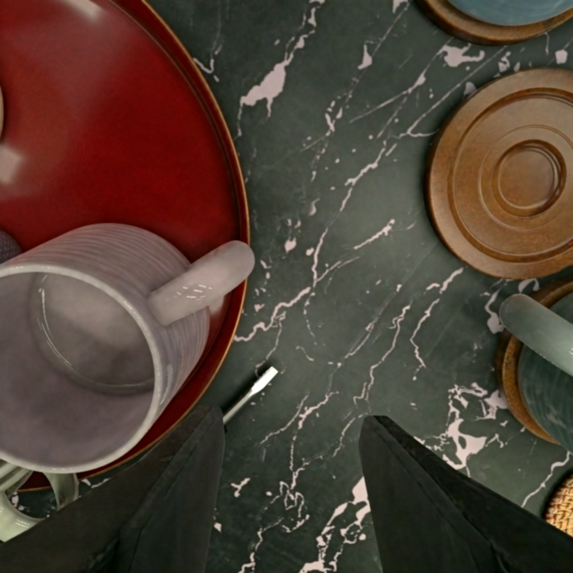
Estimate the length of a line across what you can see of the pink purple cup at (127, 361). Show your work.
Physical span ≈ 11.0 cm
Endpoints: (127, 224), (127, 451)
Span in the image = 451 − 224 = 227 px
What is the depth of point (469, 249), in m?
0.25
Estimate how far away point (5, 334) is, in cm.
22.8
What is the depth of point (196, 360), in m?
0.24
